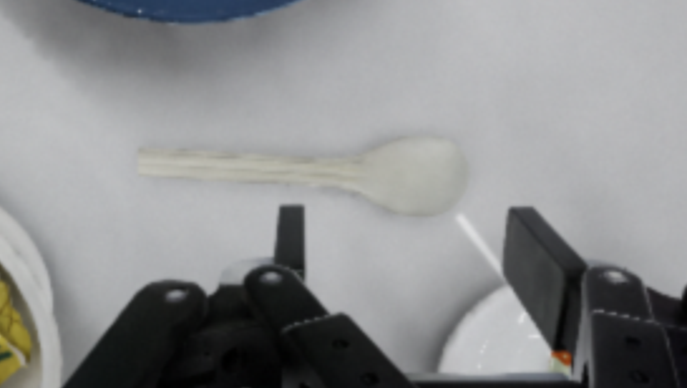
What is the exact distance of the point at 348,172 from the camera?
0.877 feet

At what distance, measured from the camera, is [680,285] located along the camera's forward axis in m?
0.30

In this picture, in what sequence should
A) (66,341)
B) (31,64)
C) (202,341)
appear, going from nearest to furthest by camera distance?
1. (202,341)
2. (31,64)
3. (66,341)

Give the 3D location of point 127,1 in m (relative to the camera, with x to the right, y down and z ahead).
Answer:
(-0.070, -0.062, 0.182)

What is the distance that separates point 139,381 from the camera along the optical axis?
0.309ft

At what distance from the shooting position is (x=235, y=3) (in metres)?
0.19

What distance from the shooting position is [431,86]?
0.26 metres

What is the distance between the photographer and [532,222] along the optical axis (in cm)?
15.8

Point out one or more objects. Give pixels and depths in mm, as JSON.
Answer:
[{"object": "spoon", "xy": [388, 182], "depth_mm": 266}]

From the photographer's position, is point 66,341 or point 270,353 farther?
point 66,341

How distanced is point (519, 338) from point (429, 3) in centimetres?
16.9

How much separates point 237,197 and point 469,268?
0.12 meters

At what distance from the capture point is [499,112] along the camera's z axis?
0.872 ft

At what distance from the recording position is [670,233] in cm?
29.2

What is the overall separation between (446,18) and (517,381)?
18.3 centimetres

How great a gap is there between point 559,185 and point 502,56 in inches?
2.69

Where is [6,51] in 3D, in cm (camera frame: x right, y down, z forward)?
(-14.5, -6.2, 24.5)

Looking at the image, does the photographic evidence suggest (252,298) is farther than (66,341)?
No
